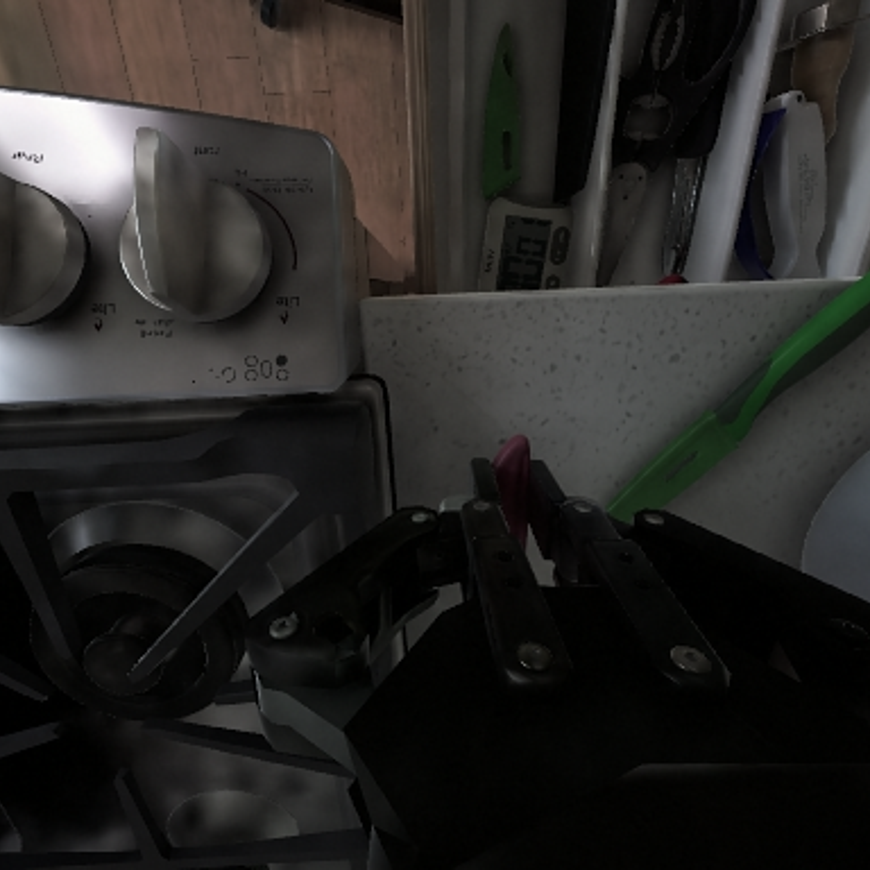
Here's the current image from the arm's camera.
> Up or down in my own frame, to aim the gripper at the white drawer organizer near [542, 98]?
up
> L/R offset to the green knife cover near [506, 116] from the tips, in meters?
0.022 right
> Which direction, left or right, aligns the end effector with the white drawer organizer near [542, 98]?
right
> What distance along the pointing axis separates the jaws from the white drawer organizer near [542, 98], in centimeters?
19.7
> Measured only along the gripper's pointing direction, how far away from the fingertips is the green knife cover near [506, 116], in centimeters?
19.1
